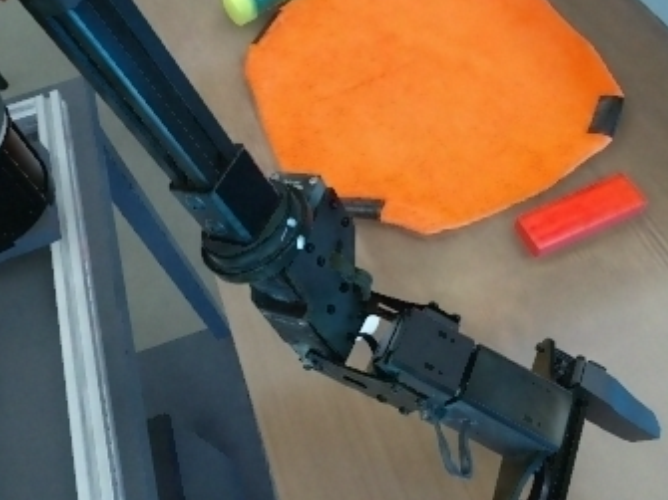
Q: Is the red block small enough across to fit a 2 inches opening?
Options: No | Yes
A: Yes
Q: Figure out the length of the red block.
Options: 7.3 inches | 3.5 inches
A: 3.5 inches
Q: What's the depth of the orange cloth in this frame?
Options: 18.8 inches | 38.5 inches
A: 18.8 inches
